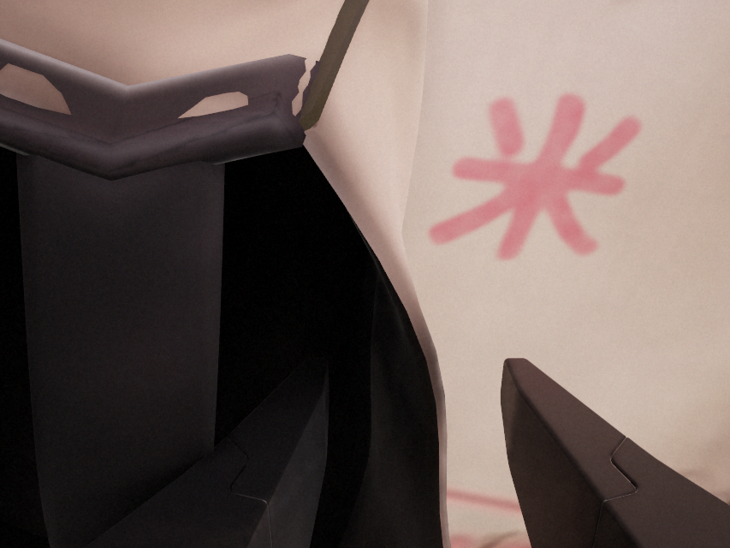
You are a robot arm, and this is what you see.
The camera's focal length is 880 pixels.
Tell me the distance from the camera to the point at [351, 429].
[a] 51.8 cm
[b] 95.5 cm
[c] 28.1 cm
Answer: [c] 28.1 cm
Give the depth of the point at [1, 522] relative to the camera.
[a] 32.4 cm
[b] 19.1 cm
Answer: [a] 32.4 cm
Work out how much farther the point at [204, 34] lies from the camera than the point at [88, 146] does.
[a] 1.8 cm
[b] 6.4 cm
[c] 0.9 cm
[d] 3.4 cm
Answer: [d] 3.4 cm
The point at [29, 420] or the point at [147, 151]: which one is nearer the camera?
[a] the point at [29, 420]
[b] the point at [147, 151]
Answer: [b] the point at [147, 151]
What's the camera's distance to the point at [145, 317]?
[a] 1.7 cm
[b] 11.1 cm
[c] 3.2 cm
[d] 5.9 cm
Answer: [b] 11.1 cm
